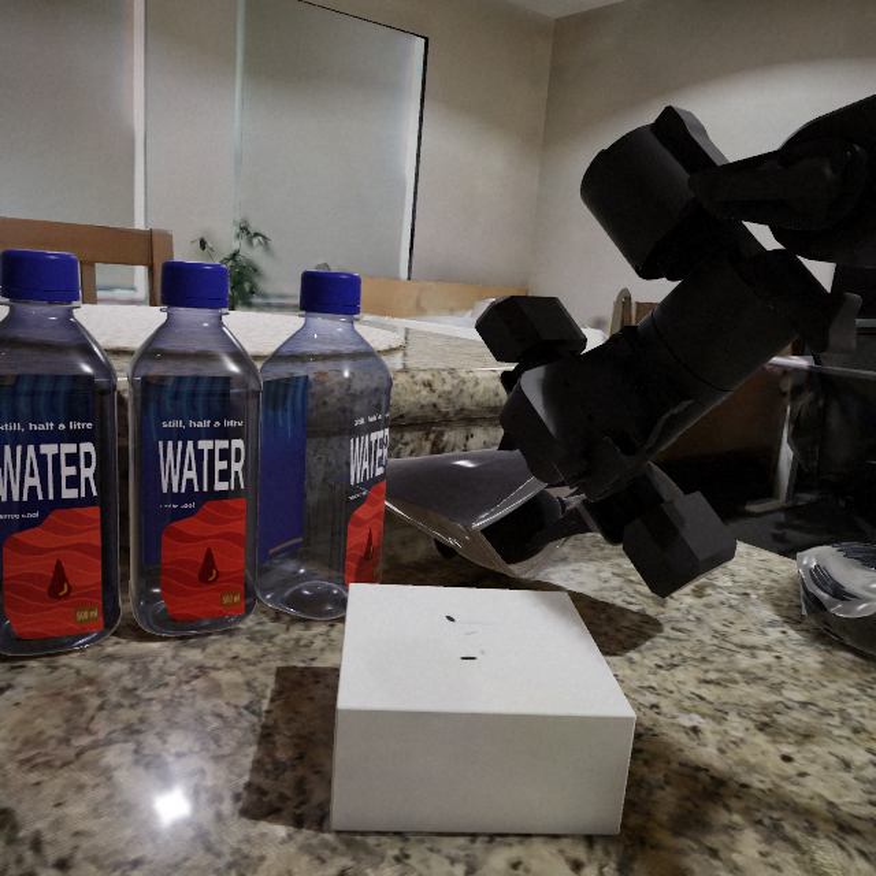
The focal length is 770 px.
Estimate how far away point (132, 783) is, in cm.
27.5
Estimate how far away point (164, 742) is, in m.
0.299
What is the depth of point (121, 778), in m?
0.277
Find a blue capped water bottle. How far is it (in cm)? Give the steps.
Pixel: (193, 568)
Edge pixels: (193, 307), (197, 633)
Size in pixels = sqrt((197 - 193)^2 + (633 - 307)^2) = 326 px
Physical size ≈ 15.6 cm
Depth = focal length * physical size / size in pixels = 770 * 15.6 / 326 = 36.8 cm
